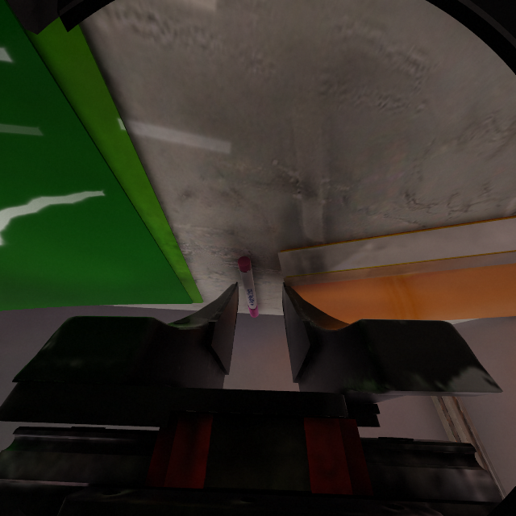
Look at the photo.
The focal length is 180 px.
Looking at the gripper, is the point at (x=370, y=310) off to its left or its right? Answer in a sentence.
The answer is right.
For the point at (x=479, y=304), what's the left/right correction for the gripper? (Unit: metres) Tell me briefly.
Looks like 0.24 m right.
After a 0.03 m push forward along its pointing axis, is the end effector still shy of the point at (x=479, y=304)?
no
